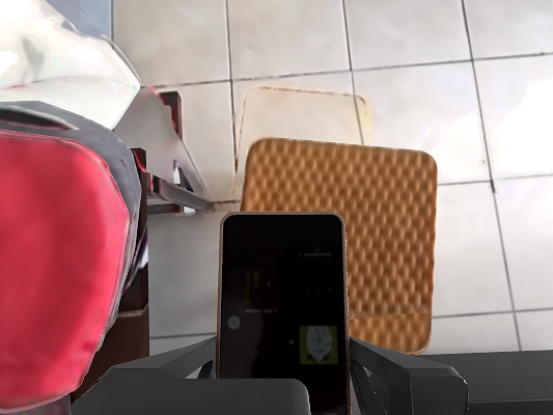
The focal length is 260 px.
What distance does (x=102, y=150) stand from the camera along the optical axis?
1.242ft

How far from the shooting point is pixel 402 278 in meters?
0.34

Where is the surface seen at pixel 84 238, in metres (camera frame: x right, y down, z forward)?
(-0.223, 0.036, 0.315)

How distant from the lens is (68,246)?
309 millimetres

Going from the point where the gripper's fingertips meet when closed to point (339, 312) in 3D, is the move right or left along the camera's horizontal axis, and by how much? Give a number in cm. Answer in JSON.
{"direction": "right", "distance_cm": 3.4}

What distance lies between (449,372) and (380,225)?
282 mm

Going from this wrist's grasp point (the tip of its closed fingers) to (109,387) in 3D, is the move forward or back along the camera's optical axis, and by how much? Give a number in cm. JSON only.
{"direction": "back", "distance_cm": 7.6}

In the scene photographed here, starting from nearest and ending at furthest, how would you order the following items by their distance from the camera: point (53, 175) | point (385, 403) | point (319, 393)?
point (319, 393)
point (53, 175)
point (385, 403)

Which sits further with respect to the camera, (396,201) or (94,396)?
(396,201)

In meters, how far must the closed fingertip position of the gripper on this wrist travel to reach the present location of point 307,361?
0.02

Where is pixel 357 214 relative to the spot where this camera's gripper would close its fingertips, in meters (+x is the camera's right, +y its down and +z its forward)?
(0.109, -0.077, 0.195)

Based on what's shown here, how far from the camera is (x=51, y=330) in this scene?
29.6 cm

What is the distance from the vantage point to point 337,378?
0.15 m

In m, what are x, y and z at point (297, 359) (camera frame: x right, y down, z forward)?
(0.013, 0.089, 0.153)

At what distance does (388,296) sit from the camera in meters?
0.34

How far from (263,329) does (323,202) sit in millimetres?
232

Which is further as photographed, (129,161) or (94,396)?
(129,161)

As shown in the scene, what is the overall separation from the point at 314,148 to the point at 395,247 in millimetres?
175

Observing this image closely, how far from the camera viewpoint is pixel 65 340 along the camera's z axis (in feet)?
0.98

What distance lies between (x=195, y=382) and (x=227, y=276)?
3.01 inches

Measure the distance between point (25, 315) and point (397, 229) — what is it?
0.45 metres

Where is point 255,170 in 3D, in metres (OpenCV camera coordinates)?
(-0.028, -0.052, 0.370)

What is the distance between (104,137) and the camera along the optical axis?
403mm

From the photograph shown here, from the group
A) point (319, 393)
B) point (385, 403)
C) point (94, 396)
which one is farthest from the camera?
point (385, 403)

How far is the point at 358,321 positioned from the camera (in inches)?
13.40

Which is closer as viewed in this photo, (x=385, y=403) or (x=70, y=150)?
(x=70, y=150)

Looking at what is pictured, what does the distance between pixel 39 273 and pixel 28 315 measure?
45 millimetres
